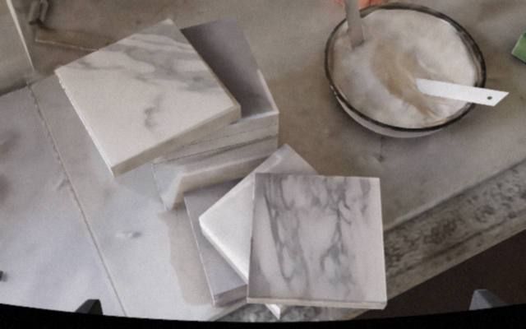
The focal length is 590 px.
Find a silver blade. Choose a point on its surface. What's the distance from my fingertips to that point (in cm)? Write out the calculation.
Where the fingertips would meet: at (285, 312), depth ≈ 14.4 cm
Silver blade: at (454, 92), depth ≈ 55.1 cm
Forward = object depth - fingertip depth = 55.1 - 14.4 = 40.7 cm
Right of the fingertips ≈ 17.3 cm
Down from the fingertips ≈ -10.3 cm
Total distance = √(forward² + right² + down²) = √(40.7² + 17.3² + (-10.3)²) = 45.4 cm
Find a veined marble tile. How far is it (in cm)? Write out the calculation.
Pixel: (314, 231)
Edge pixels: (250, 238), (383, 243)
Size in the image = √((383 - 250)² + (243 - 238)²) = 133 px
Actual size ≈ 9.9 cm
Depth = focal length × actual size / size in the image = 590 × 9.9 / 133 = 43.9 cm
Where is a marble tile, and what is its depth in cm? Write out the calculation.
Pixel: (163, 106)
Edge pixels: (83, 124), (207, 65)
Size in the image = √((207 - 83)² + (124 - 65)²) = 137 px
Actual size ≈ 10.1 cm
Depth = focal length × actual size / size in the image = 590 × 10.1 / 137 = 43.5 cm
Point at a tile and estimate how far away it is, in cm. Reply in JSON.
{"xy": [274, 130], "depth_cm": 46.4}
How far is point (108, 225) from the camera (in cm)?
52.2
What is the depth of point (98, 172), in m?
0.55
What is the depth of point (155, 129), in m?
0.42
